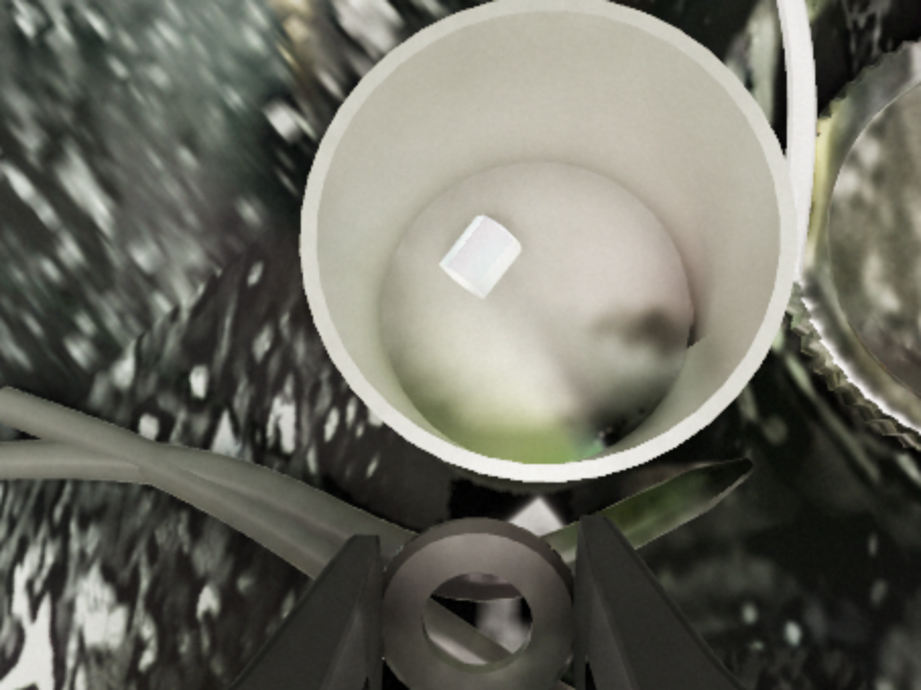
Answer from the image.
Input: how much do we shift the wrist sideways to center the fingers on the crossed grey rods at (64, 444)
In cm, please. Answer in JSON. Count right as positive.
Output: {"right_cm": -7.0}
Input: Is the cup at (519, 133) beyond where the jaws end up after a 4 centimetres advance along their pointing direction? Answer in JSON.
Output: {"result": true}
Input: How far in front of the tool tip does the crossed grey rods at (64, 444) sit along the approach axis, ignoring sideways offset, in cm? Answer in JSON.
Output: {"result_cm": 6.0}
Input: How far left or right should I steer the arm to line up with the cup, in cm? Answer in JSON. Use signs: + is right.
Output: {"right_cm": 0.5}
